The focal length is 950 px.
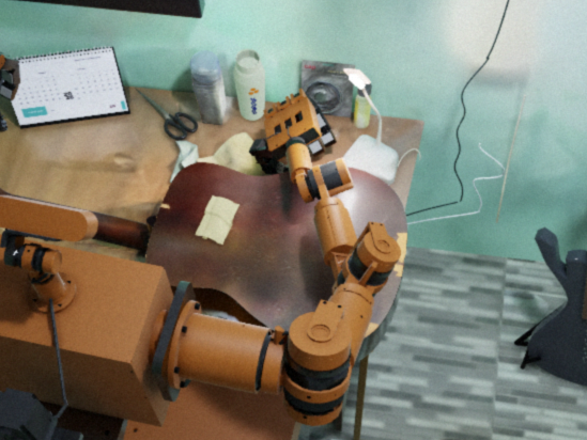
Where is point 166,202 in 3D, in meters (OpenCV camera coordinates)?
(-0.279, -0.039, 2.094)

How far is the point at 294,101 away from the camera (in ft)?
7.121

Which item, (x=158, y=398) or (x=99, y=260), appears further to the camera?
(x=158, y=398)

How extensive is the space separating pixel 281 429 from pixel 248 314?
50.2 centimetres

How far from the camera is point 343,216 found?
1.858 m

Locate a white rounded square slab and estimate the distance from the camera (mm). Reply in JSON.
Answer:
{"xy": [373, 156], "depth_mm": 2269}

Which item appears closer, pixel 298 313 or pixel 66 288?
pixel 66 288

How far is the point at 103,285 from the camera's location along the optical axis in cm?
143.1

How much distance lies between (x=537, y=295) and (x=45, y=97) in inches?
60.28

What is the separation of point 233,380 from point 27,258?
352mm

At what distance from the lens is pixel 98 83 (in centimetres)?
231.6

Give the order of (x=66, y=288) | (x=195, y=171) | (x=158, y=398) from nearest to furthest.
(x=66, y=288) → (x=158, y=398) → (x=195, y=171)

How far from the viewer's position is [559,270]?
2405 millimetres

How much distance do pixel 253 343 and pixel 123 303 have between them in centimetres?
20.2

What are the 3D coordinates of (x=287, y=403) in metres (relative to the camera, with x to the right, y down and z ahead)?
(-0.010, 0.283, 1.461)

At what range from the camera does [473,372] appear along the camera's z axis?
2734 millimetres

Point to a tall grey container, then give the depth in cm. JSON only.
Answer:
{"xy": [206, 104], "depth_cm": 230.2}

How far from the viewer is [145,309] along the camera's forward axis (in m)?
1.409

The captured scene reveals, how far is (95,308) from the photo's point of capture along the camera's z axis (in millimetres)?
1412

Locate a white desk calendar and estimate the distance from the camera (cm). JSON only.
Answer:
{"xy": [96, 84], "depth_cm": 231.7}
